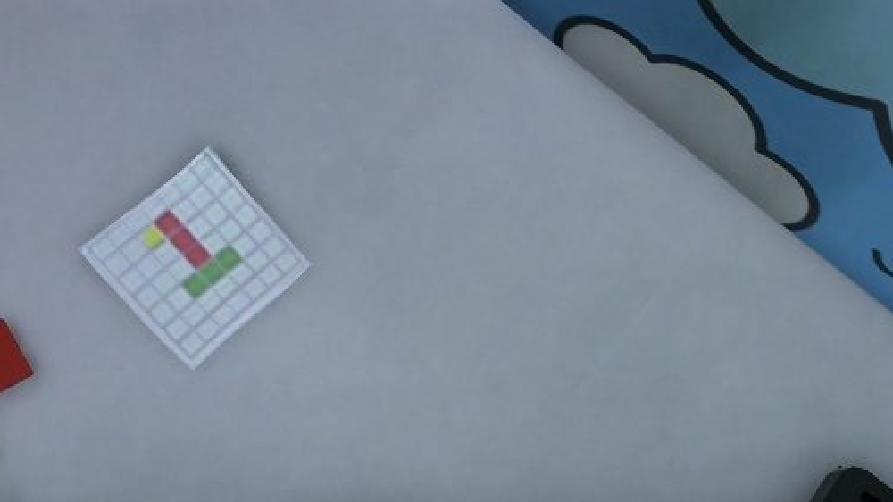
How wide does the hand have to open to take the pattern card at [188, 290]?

67mm

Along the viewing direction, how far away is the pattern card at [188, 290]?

456mm

